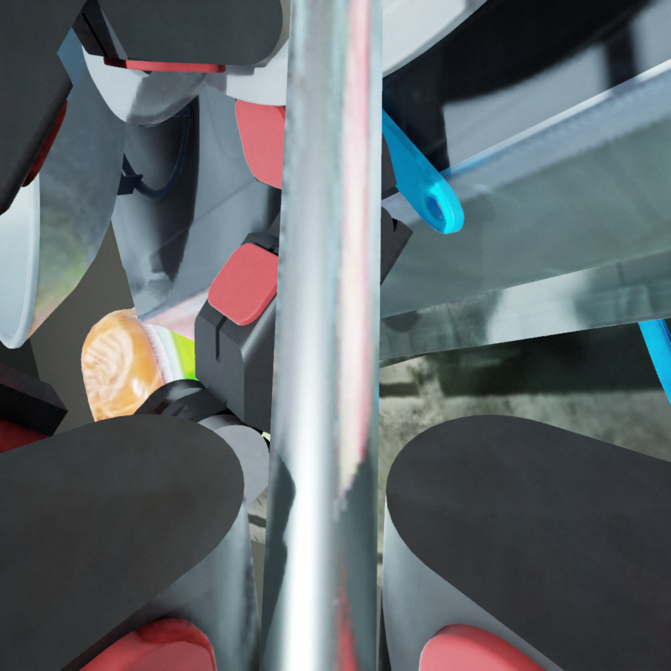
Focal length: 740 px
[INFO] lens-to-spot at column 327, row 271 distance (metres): 0.083
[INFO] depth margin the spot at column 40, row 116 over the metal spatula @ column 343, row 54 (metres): 0.097
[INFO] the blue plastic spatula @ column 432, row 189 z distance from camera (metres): 0.295
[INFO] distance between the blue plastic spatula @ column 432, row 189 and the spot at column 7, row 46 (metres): 0.167
